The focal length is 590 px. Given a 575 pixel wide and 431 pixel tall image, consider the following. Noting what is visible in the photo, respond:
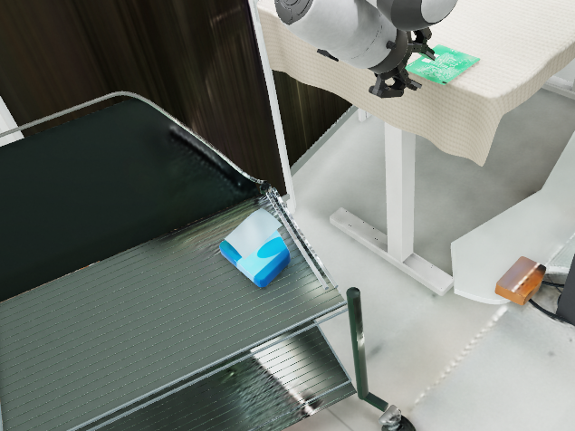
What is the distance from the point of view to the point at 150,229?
120.0 centimetres

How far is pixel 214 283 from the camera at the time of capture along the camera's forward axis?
1.107 m

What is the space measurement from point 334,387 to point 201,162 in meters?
0.557

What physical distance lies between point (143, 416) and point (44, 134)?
2.090 feet

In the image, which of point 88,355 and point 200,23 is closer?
point 88,355

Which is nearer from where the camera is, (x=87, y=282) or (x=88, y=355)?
(x=88, y=355)

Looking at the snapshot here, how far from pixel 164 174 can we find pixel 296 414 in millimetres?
570

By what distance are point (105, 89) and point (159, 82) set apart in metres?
0.126

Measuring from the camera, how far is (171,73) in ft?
4.272

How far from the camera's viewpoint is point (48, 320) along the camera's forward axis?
3.605 feet

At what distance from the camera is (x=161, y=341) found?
40.60 inches

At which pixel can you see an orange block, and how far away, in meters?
[528,280], 1.483 meters

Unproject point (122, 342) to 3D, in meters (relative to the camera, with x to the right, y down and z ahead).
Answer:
(-0.291, 0.225, 1.043)

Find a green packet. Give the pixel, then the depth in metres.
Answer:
(442, 73), 0.971 metres

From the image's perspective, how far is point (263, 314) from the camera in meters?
1.044

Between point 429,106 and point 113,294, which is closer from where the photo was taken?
point 429,106

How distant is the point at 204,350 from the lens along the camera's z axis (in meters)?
1.009

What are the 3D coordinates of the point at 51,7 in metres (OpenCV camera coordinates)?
(-0.435, -0.383, 1.070)

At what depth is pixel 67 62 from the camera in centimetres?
114.3

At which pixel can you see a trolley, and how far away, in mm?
(247, 349), 999 mm
